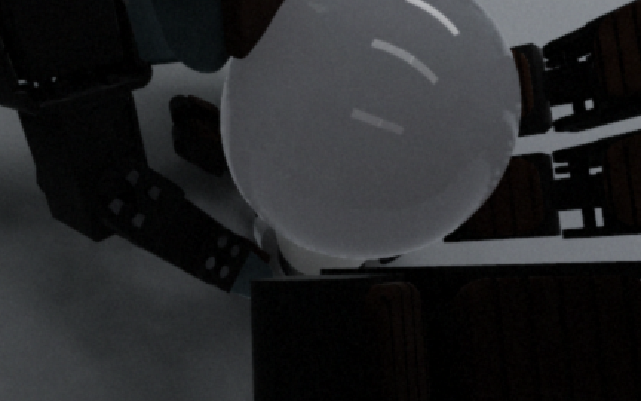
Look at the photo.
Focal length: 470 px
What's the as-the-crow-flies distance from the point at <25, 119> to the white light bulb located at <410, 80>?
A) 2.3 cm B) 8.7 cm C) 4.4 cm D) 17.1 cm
B)
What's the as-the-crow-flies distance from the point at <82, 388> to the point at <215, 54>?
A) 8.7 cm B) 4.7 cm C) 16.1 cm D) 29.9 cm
C)
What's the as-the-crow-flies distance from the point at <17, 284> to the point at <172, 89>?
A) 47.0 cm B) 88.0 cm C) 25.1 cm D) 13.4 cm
D)
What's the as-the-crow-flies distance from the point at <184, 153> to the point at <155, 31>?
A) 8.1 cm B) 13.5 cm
A)
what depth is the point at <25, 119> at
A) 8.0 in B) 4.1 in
B)
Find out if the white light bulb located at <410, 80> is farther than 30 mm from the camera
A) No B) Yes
B)
